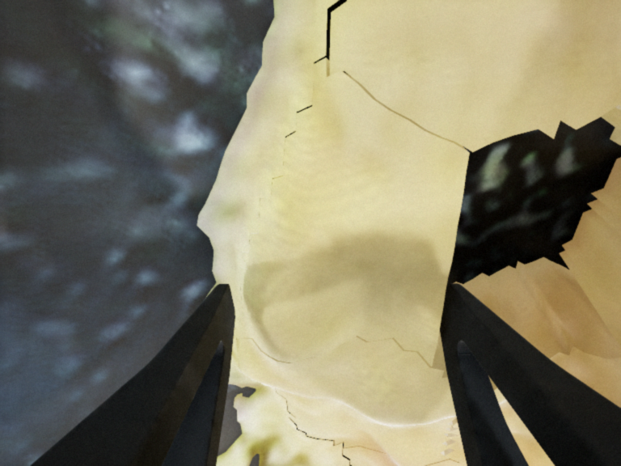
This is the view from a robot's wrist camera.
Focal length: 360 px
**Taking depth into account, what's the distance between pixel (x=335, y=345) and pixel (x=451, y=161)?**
2.5 inches.

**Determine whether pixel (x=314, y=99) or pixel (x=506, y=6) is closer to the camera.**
Pixel (x=506, y=6).

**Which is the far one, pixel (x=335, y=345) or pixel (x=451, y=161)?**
Pixel (x=335, y=345).

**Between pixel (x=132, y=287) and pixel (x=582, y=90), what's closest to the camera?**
Pixel (x=582, y=90).

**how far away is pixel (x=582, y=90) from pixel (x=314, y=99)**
2.1 inches.

